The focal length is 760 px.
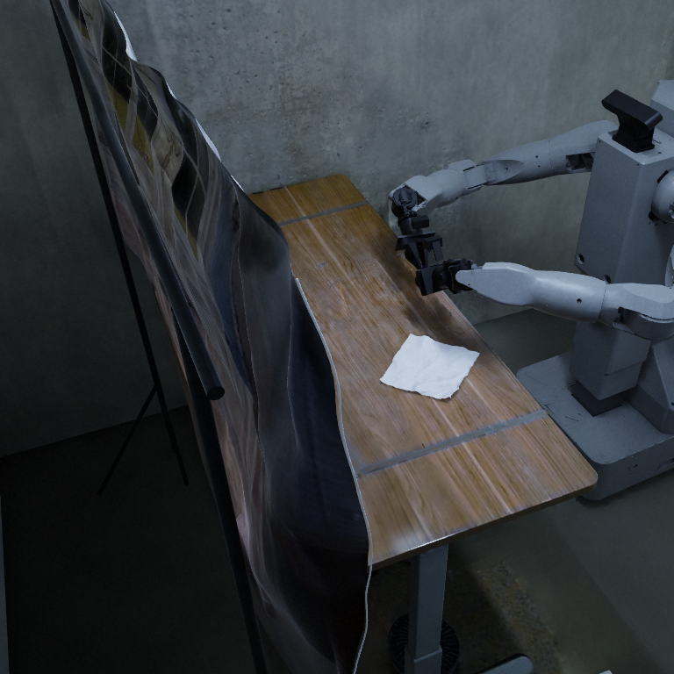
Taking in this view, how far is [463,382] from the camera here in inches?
72.62

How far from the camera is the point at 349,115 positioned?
254.7 cm

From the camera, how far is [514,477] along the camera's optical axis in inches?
63.64

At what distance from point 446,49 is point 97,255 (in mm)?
1343

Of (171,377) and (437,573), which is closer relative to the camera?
(437,573)

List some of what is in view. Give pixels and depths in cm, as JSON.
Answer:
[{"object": "white tissue paper", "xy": [419, 361], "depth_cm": 190.7}]

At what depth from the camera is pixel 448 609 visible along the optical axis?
233.6 cm

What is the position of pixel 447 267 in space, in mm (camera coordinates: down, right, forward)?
(-170, 268, 1855)

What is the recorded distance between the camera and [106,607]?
239.1 centimetres

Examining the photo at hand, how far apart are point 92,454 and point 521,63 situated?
2111 mm

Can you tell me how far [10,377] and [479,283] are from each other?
1.774 m

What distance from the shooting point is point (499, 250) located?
314.7 cm

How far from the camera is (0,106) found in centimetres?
215.5

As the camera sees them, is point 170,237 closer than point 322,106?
Yes

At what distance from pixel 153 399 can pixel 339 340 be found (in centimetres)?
125.5

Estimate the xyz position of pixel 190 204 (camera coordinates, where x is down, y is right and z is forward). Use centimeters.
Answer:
(-21.6, -23.9, 124.5)

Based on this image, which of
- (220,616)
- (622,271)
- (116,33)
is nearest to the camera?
(116,33)

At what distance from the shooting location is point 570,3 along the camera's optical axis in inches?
101.75
